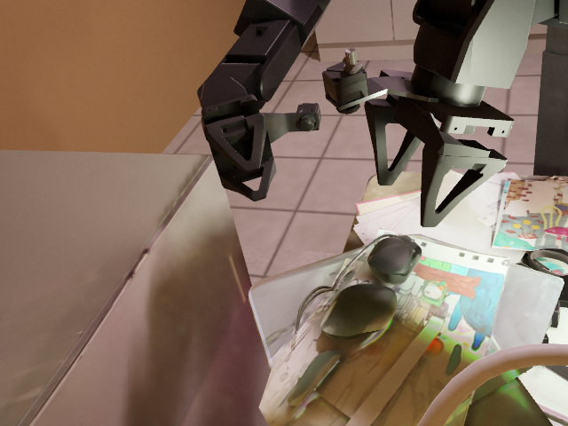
(1) Report the depth difference of the pink edged sheet seen at (394, 200) with respect to pixel (336, 425).
Solution: 0.385 m
(2) In this picture, how far from the camera is the desk lamp seen at (557, 354)?
Solution: 0.248 m
(3) depth of the coloured punched sheet seen at (426, 336)
Solution: 0.500 m
(4) depth of pixel (404, 414)
Solution: 0.451 m
(5) Give me the direct distance from pixel (443, 66) to the coloured punched sheet seen at (426, 336).
Solution: 0.217 m
(6) Which of pixel (226, 141) or pixel (295, 366) is the shorter distance from the camera?
Solution: Pixel (295, 366)
